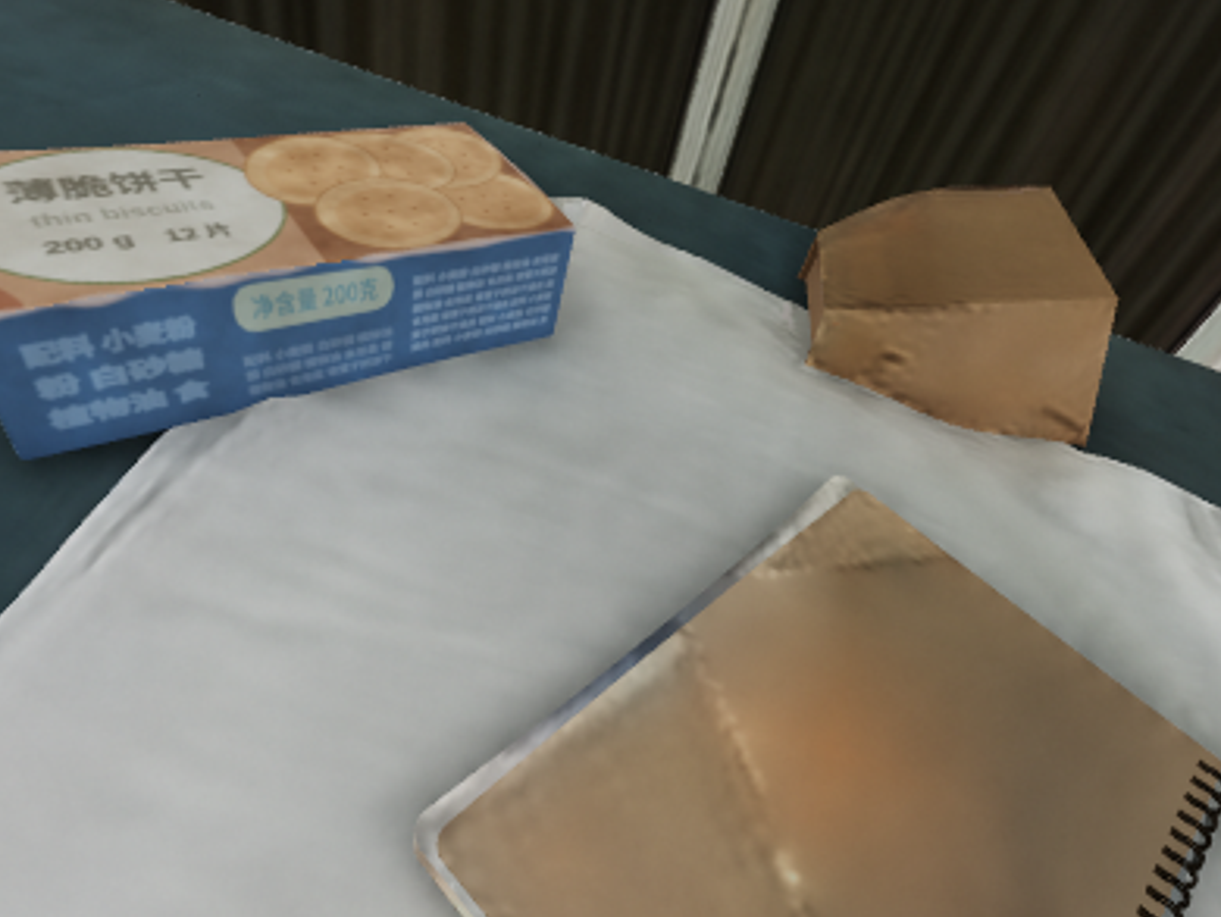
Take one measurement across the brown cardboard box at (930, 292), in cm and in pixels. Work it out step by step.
Real size ~ 14.8 cm
Edge pixels: (801, 267), (1111, 329)
Apparent size = sqrt((1111 - 801)**2 + (329 - 267)**2) = 316 px
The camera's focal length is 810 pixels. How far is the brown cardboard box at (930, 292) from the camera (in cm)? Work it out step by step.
Distance from the camera = focal length * real size / apparent size = 810 * 14.8 / 316 = 37.9 cm
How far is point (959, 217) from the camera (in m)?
0.418
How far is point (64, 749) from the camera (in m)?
0.196
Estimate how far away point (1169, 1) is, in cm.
56.3
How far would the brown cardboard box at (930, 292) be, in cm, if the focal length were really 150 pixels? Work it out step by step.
Distance from the camera = focal length * real size / apparent size = 150 * 14.8 / 316 = 7.0 cm
